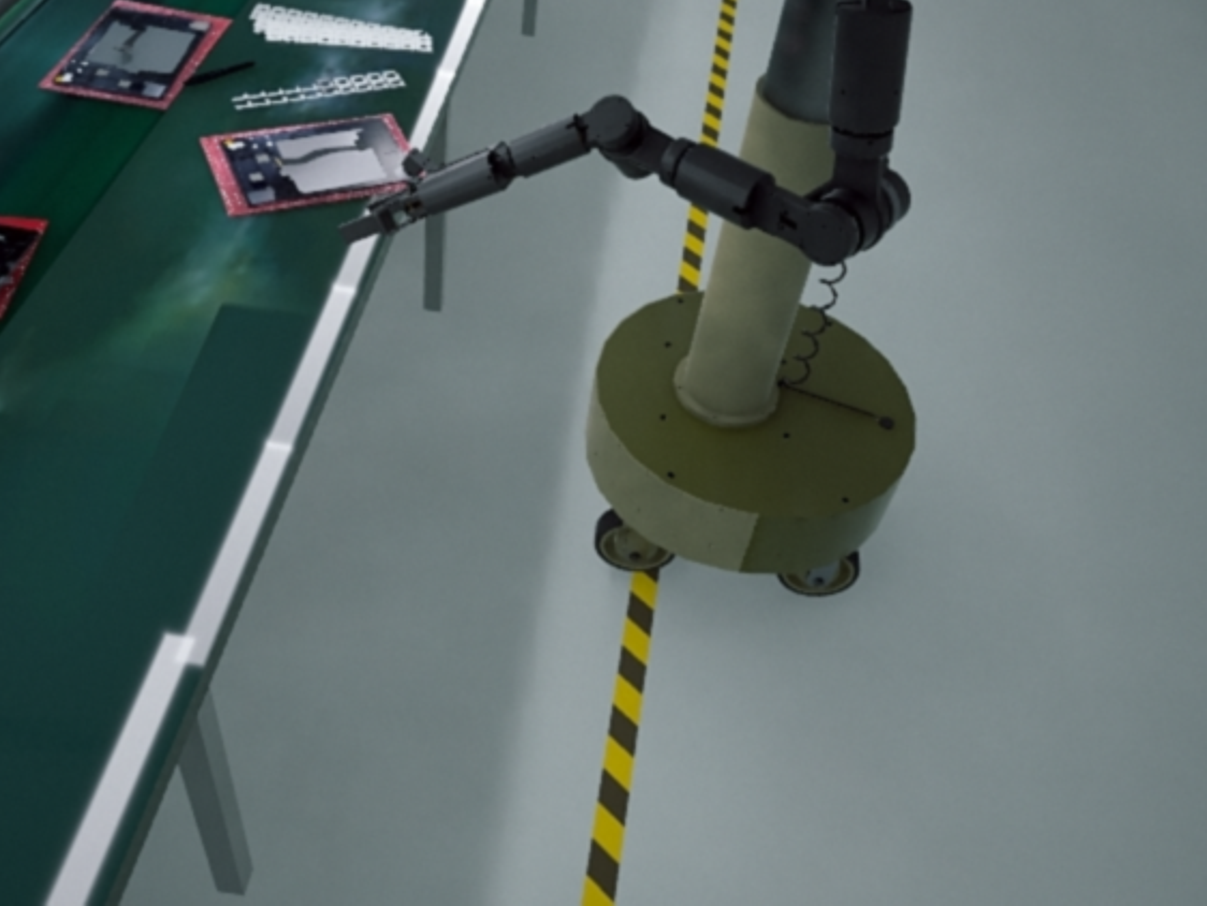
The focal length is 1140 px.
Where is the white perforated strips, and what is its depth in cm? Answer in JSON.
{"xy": [312, 37], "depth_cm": 191.2}
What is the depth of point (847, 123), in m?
1.134
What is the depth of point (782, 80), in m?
1.560
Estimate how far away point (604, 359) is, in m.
2.059
